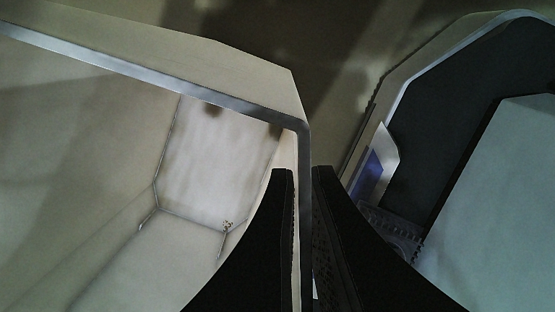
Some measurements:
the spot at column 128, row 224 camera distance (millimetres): 508
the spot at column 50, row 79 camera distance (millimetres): 250
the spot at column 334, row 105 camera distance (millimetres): 570
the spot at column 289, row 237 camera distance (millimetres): 93
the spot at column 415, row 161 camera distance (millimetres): 414
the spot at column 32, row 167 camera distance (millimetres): 270
